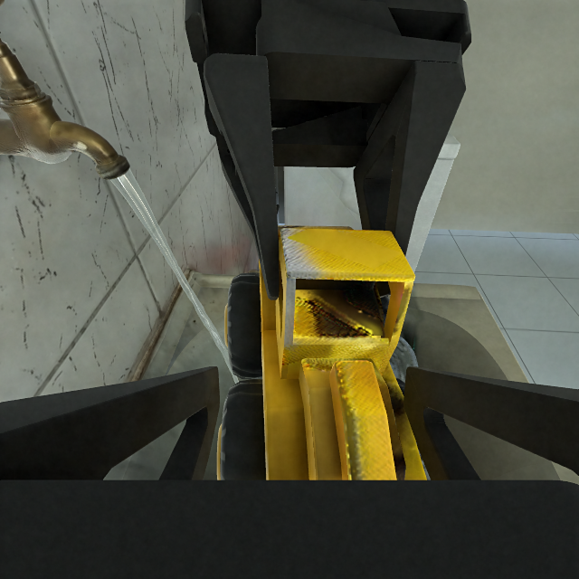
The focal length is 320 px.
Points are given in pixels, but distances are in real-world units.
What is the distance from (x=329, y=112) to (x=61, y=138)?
165 millimetres

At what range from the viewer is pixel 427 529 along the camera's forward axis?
21mm

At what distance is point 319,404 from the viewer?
0.092 meters

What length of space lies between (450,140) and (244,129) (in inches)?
49.75

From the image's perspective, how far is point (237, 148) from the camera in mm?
103

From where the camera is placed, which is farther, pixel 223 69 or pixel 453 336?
pixel 453 336

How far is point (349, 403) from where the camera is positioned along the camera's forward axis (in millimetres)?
83

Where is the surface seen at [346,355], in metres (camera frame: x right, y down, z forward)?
(0.020, 0.023, 0.110)

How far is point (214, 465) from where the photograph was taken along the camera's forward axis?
0.501m

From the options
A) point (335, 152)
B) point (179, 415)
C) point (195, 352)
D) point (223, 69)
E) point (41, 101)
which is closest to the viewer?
point (179, 415)

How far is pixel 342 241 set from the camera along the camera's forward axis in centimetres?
10.7

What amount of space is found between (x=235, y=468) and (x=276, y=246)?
7.8cm

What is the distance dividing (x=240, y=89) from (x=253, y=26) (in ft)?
0.114

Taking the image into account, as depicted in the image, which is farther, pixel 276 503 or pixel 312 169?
pixel 312 169

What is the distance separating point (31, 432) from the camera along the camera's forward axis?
3.2 centimetres

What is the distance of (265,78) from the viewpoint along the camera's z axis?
0.099 metres

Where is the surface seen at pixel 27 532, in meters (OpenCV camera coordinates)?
(-0.017, 0.016, 0.021)
